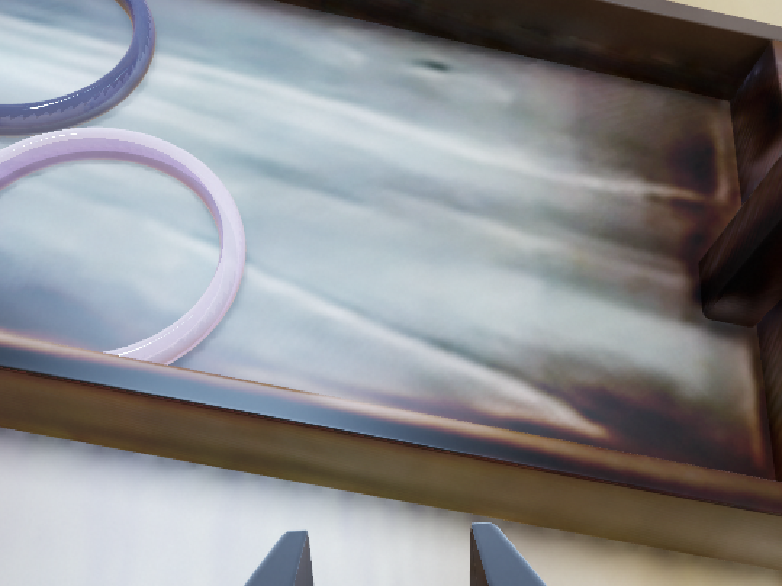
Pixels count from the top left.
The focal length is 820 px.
How far vertically does the dark slate-blue bangle at (102, 90) sit from the gripper's forward line, in the gripper's own frame? Tell me briefly. Answer: It's 35 mm up.
Must the jaws be moved left so they line up with the lavender bangle bracelet? (yes/no) Answer: Yes
Give me the side offset to the dark slate-blue bangle at (102, 90), measured from the fingertips. Tell me briefly. Answer: I'd say 70 mm left.
hmm, the spot at (157, 19)... left of my hand or right? Tell me briefly. Answer: Left, I think.
How far away along the pointing direction is the dark slate-blue bangle at (102, 90) from the gripper fingertips? Tell me briefly. Answer: Something like 129 mm.
